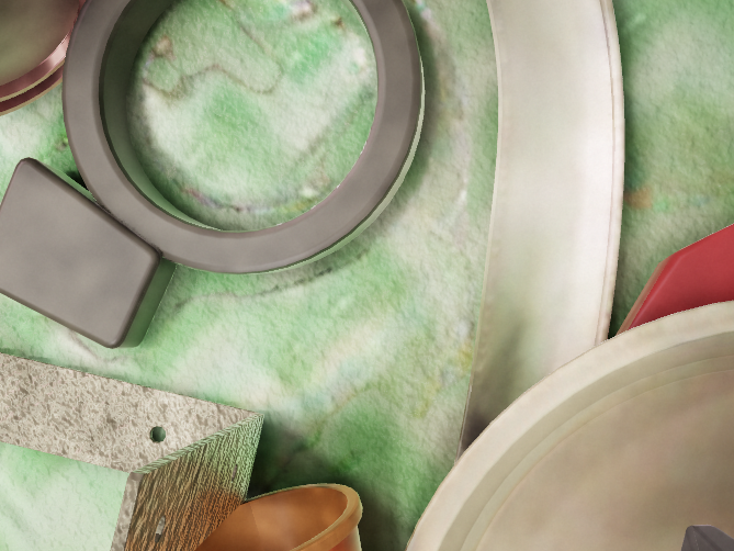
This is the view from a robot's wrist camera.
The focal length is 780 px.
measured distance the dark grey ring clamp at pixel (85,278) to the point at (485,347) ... 12.2 centimetres
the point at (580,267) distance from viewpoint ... 23.6 centimetres
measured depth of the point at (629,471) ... 21.6 centimetres
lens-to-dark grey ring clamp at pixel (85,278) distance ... 23.1 centimetres
